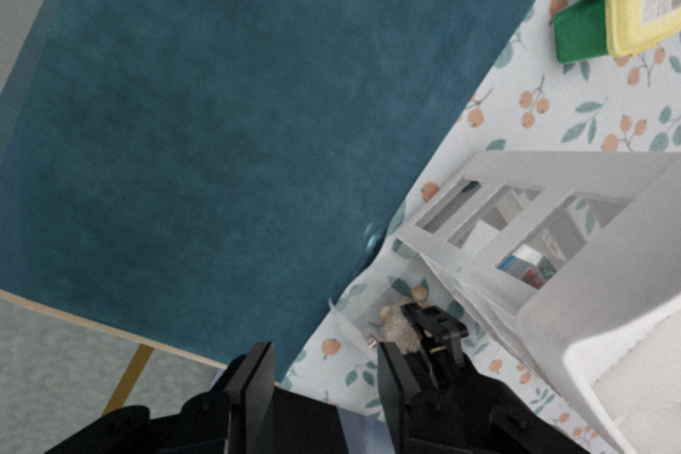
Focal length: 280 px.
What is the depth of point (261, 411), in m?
0.10
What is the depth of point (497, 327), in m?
0.25
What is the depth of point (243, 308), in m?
0.33
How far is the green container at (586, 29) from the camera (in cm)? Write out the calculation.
True span ≈ 5.3 cm
Edge pixels: (553, 33), (606, 29)
Apparent span = √((606 − 553)² + (33 − 29)²) = 53 px
Distance from the camera = focal length × true span ÷ apparent span = 280 × 5.3 ÷ 53 = 28.0 cm
